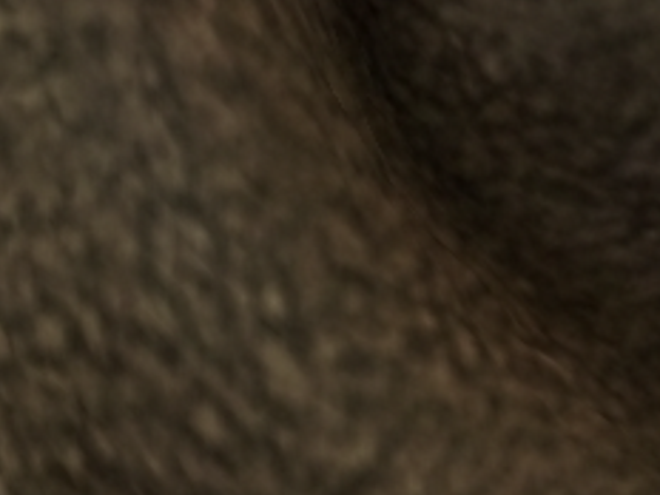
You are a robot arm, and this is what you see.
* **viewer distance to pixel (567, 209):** 14 centimeters
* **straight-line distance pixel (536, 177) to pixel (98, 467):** 4 centimeters
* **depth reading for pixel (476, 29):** 14 centimeters
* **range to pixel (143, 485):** 13 centimeters
